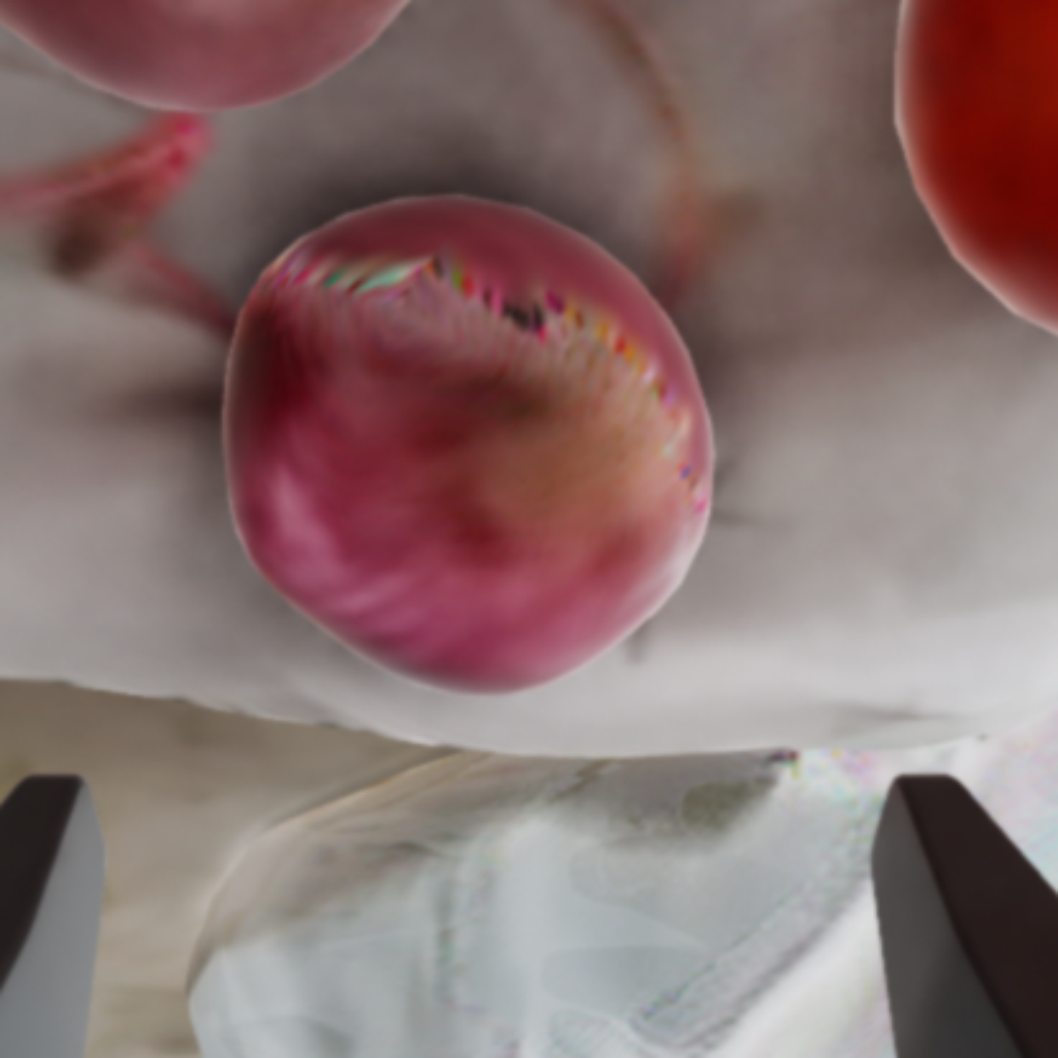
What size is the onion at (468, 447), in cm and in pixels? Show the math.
Real span ≈ 4.4 cm
Edges: (278, 257), (643, 622)
Span in the image = √((643 - 278)² + (622 - 257)²) = 516 px
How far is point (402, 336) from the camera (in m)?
0.11
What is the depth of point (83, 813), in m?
0.10
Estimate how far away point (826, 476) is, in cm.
15.2
